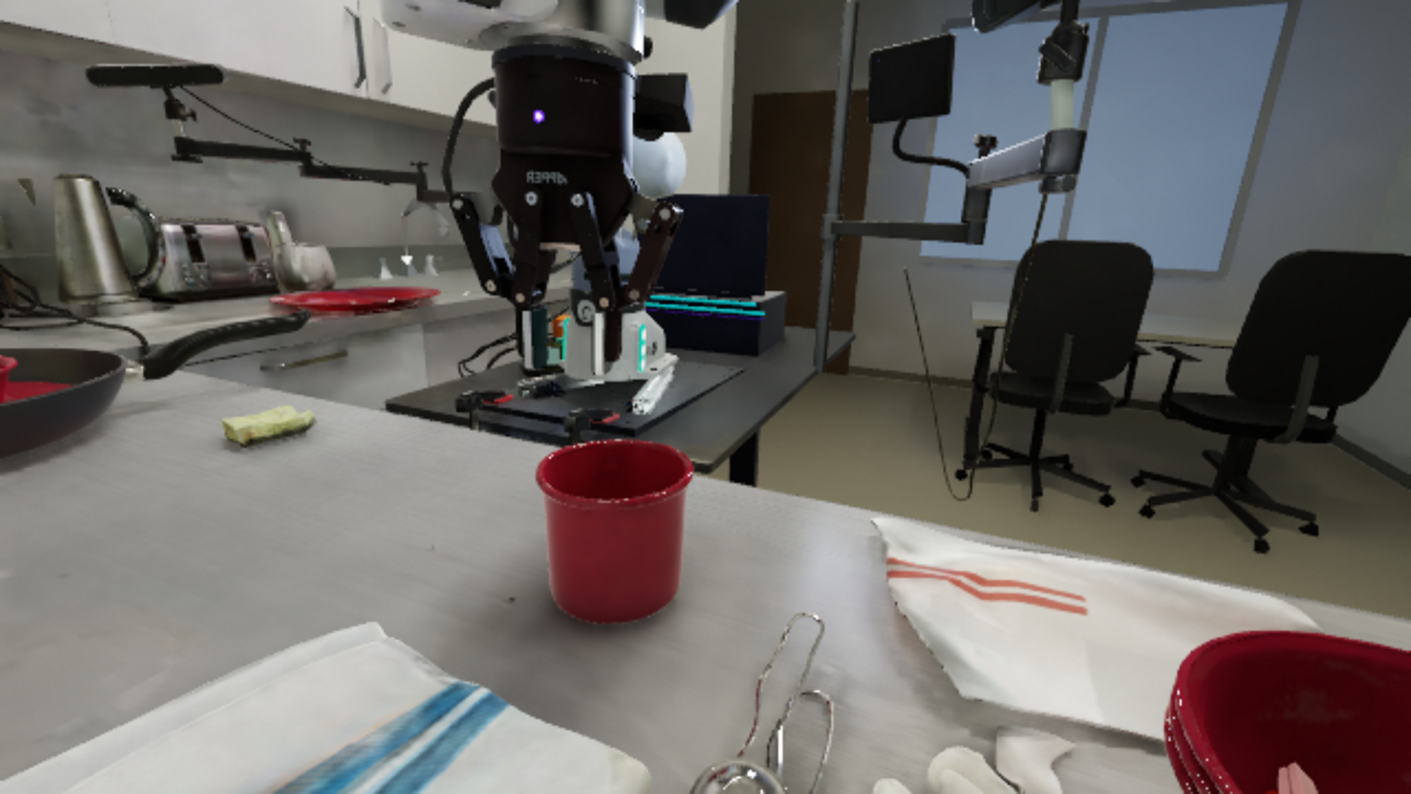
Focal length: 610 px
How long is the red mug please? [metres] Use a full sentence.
Measured along its longest side, the red mug is about 0.114 m.
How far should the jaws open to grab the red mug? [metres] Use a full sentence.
To fit around the red mug, the fingers should spread 0.077 m.
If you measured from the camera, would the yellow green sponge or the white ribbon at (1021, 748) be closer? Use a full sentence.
Of the yellow green sponge and the white ribbon at (1021, 748), the lower depth value goes to the white ribbon.
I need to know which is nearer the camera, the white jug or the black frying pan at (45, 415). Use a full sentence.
Between the white jug and the black frying pan at (45, 415), the one closer to the camera is the black frying pan.
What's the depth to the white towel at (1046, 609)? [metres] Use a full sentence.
The white towel at (1046, 609) has a depth from the camera of 0.351 m.
